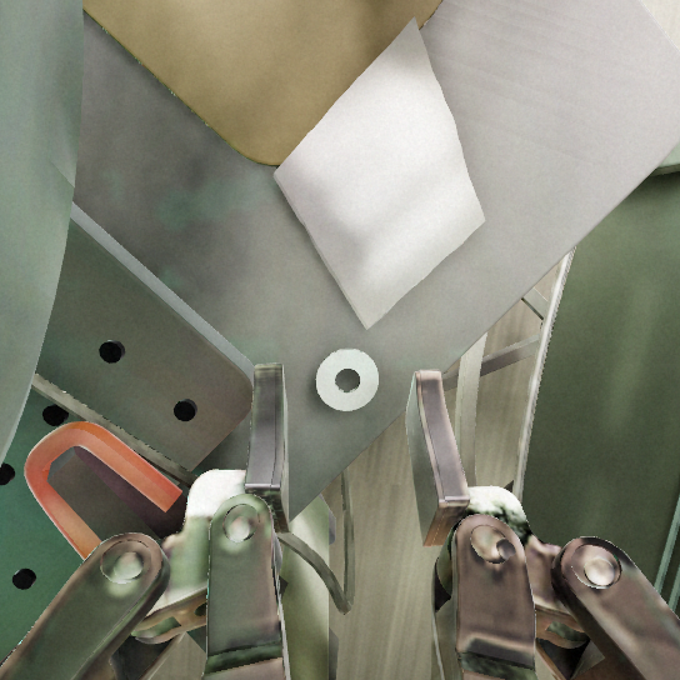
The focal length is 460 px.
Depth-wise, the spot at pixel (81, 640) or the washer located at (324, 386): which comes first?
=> The spot at pixel (81, 640)
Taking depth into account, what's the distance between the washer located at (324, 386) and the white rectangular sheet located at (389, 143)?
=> 7.3 centimetres
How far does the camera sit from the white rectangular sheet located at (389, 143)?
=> 12.9 centimetres
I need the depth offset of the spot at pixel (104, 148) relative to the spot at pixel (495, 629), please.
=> 5.7 centimetres
